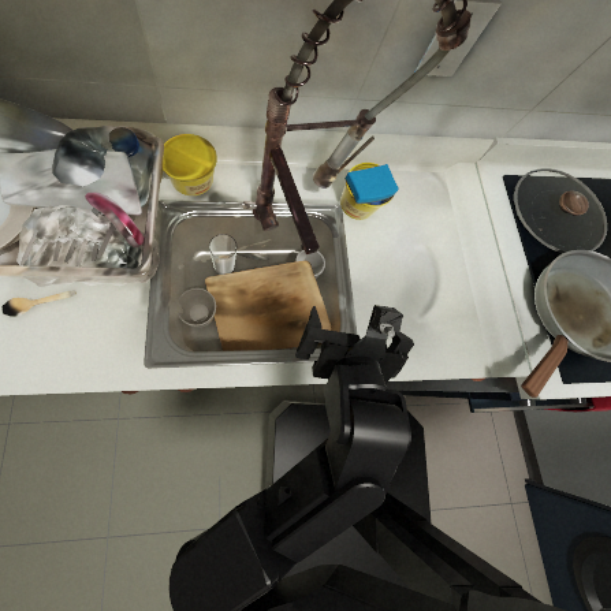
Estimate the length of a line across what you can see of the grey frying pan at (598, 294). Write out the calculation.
True size ≈ 22.2 cm
Edge pixels: (553, 261), (590, 357)
Size in the image = √((590 − 553)² + (357 − 261)²) = 103 px
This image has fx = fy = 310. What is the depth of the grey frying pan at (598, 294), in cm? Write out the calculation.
Distance from the camera = focal length × true size ÷ size in the image = 310 × 22.2 ÷ 103 = 66.8 cm
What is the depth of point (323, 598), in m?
0.325
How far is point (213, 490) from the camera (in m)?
1.327
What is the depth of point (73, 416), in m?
1.352
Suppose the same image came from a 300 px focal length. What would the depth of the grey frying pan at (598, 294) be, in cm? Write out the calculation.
Distance from the camera = focal length × true size ÷ size in the image = 300 × 22.2 ÷ 103 = 64.7 cm
